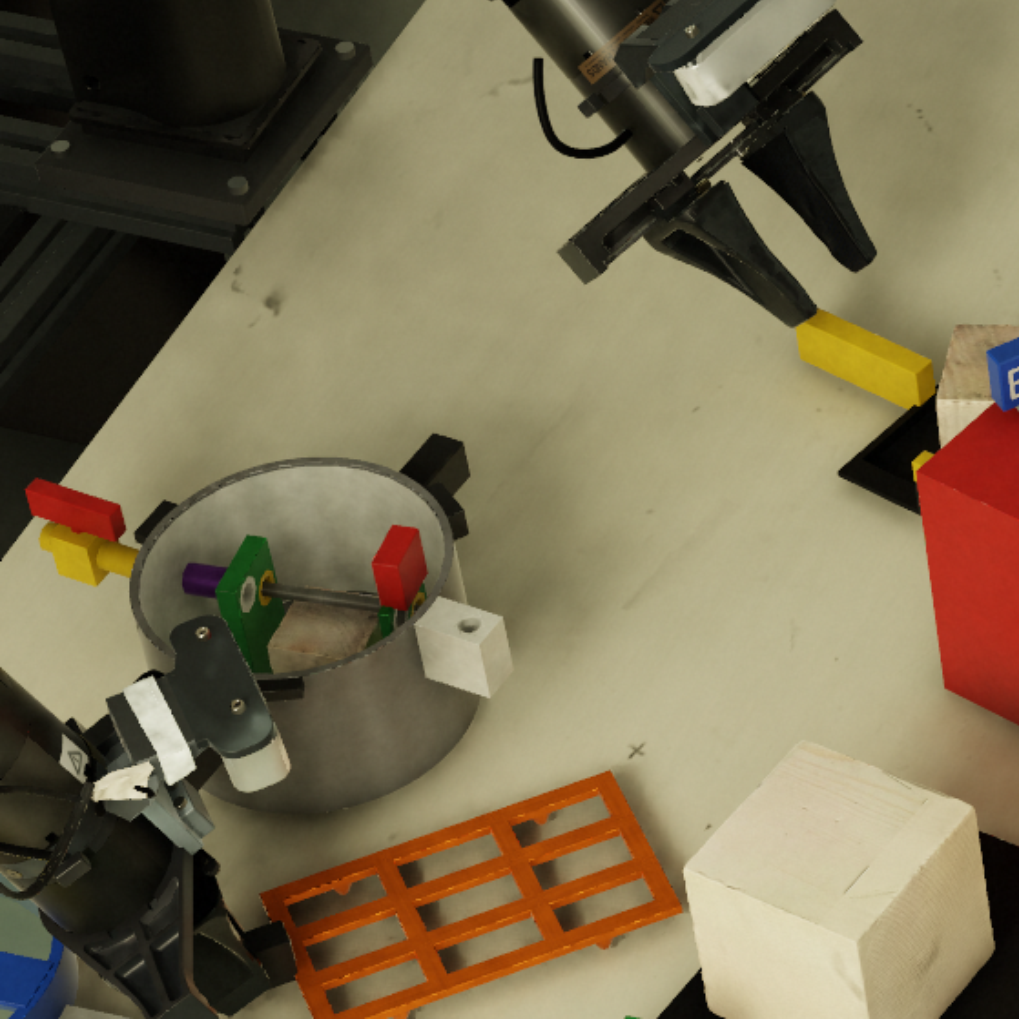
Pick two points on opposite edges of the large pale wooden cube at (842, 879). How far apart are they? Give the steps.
Real size ≈ 11.4 cm
Opposite edges: (685, 879), (983, 879)
Size in pixels = 983 − 685 = 298 px
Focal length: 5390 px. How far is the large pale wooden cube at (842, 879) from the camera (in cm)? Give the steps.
Distance = focal length × real size / size in pixels = 5390 × 11.4 / 298 = 206.2 cm
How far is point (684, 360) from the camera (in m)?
2.35
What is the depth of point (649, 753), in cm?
216.5
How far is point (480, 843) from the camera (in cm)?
213.9
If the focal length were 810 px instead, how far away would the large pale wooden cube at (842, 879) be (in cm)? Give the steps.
Distance = focal length × real size / size in pixels = 810 × 11.4 / 298 = 31.0 cm
